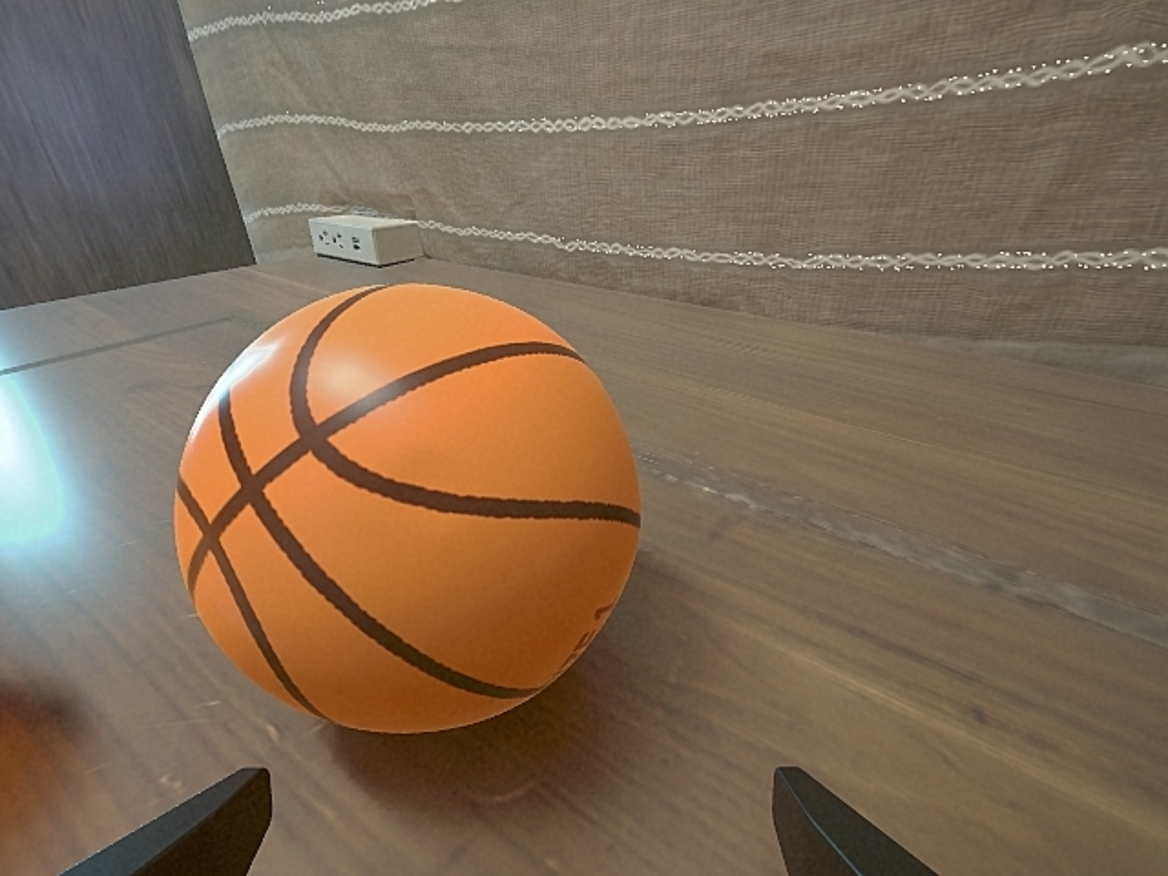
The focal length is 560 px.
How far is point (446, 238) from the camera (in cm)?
69.4
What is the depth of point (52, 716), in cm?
16.7
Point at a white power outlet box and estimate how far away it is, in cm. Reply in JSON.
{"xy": [382, 238], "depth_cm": 68.0}
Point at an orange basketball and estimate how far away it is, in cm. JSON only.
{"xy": [448, 526], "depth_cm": 10.7}
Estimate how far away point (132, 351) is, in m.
0.442
